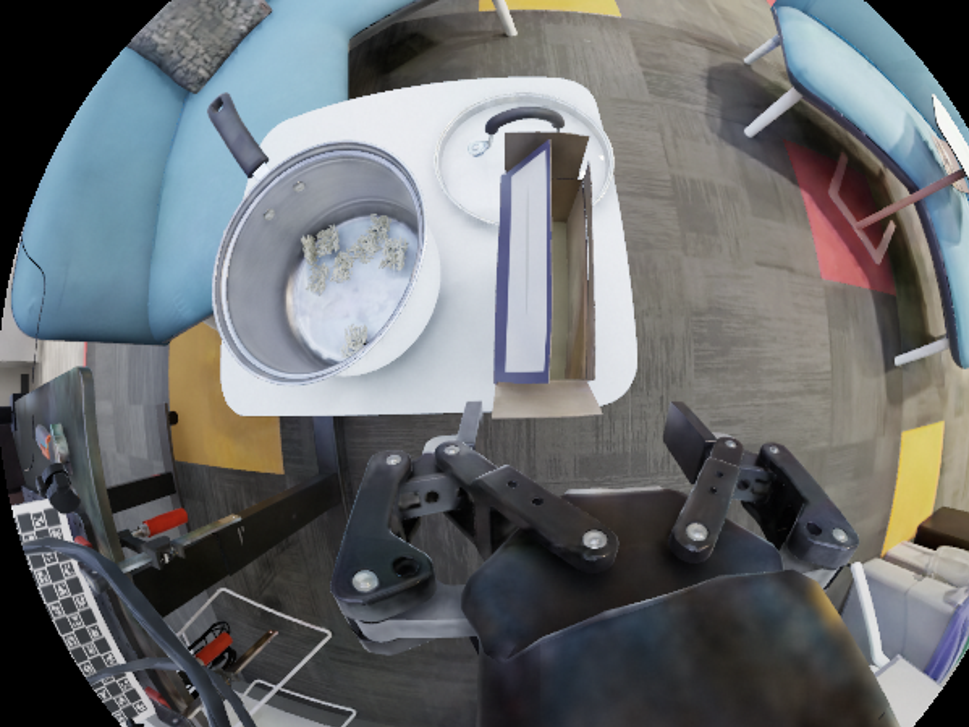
[request] Looking at the image, how far left or right of the fingertips is the saucepan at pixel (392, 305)? Use centimeters.
[reply] Left: 13.1 cm
[request] Tell me the distance from the viewpoint to the saucepan. Use centimeters.
[reply] 28.6 cm
[request] Find the left/right offset of the spot at pixel (502, 256) relative to the tips of the gripper. Use centimeters.
[reply] Left: 3.4 cm
